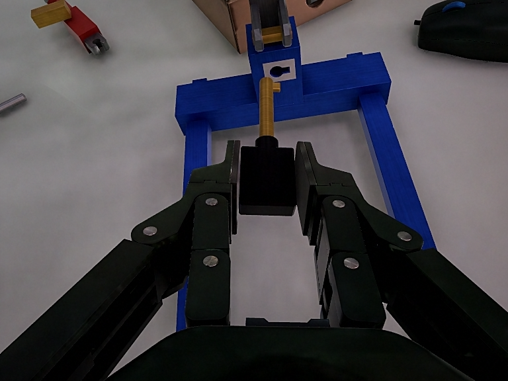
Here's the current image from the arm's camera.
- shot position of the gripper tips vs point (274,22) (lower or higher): lower
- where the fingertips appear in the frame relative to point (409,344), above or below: above
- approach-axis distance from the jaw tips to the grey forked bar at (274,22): 9.1 cm
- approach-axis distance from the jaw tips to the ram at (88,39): 26.7 cm
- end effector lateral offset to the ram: left by 17.4 cm
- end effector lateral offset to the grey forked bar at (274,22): right by 0.7 cm
